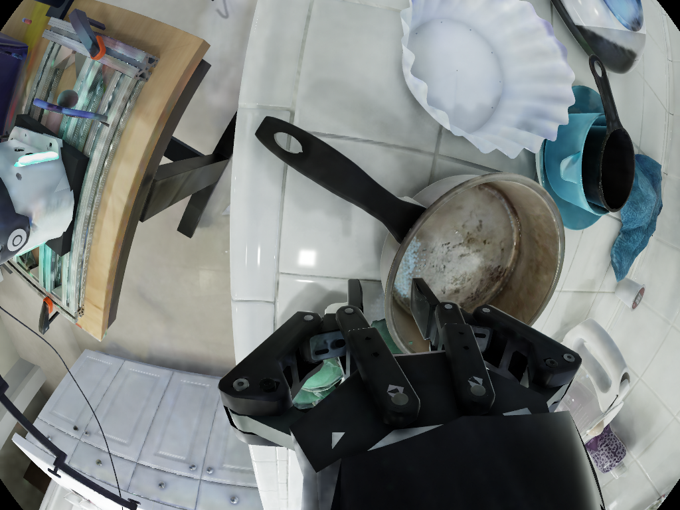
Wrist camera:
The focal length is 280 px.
**For the base cabinet door located at column 129, row 397 and the paper coffee filter located at column 511, row 80, how much farther from the camera is the first?
A. 60 centimetres
B. 87 centimetres**
B

**how far between the paper coffee filter located at column 511, row 80 and the black cylindrical container located at column 610, row 190
A. 15 centimetres
B. 5 centimetres
C. 26 centimetres
D. 9 centimetres**
A

**What's the z-distance of the counter drawer located at column 166, row 487 from the camera?
A. 70 centimetres
B. 134 centimetres
C. 258 centimetres
D. 497 centimetres**
A

**What's the range from the camera to the point at column 377, row 396?
A. 13 centimetres
B. 7 centimetres
C. 4 centimetres**
B

**How far away from the viewer does the black cylindrical container located at column 610, row 190 sit?
A. 59 centimetres
B. 10 centimetres
C. 32 centimetres
D. 18 centimetres**
D

**Checking: how far is the counter drawer located at column 166, row 487 from the point at column 415, row 285?
A. 212 centimetres
B. 346 centimetres
C. 130 centimetres**
C

**From the camera's point of view, is the point at column 590, row 91 or the point at column 601, row 250 farther away?
A. the point at column 601, row 250
B. the point at column 590, row 91**
A

